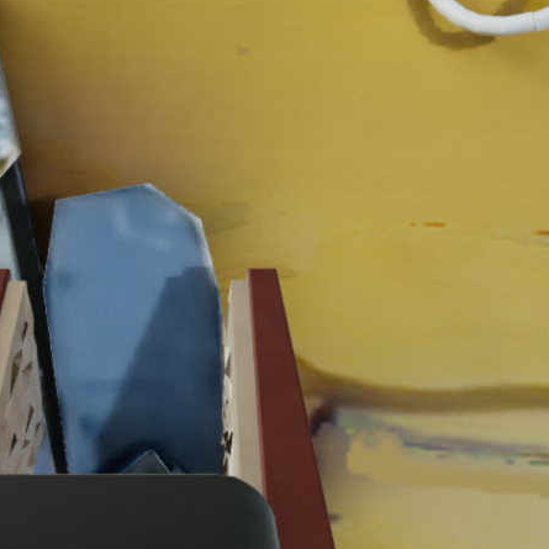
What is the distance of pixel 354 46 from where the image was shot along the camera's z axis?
204mm

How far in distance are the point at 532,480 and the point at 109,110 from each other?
0.329 ft

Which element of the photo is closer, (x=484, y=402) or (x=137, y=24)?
(x=484, y=402)

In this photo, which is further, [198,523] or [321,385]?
[321,385]

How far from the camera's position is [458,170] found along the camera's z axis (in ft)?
0.632

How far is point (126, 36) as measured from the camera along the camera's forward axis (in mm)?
203

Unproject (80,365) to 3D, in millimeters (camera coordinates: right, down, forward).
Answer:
(-25, 12, 135)

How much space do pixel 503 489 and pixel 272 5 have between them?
0.103 meters

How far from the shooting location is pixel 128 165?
19.1 cm

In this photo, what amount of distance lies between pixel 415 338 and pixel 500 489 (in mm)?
28

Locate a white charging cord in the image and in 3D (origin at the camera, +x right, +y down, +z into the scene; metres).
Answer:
(464,20), at (0.035, -0.046, 0.193)

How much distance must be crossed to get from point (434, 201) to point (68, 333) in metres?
0.080

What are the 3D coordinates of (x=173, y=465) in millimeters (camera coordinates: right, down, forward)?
(-13, 24, 130)

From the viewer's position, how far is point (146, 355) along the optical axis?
0.446 ft

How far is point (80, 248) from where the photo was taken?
0.142m

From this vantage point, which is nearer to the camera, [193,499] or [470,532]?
[193,499]

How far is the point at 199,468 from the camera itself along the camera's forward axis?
0.427 ft

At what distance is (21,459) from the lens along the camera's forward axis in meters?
0.115
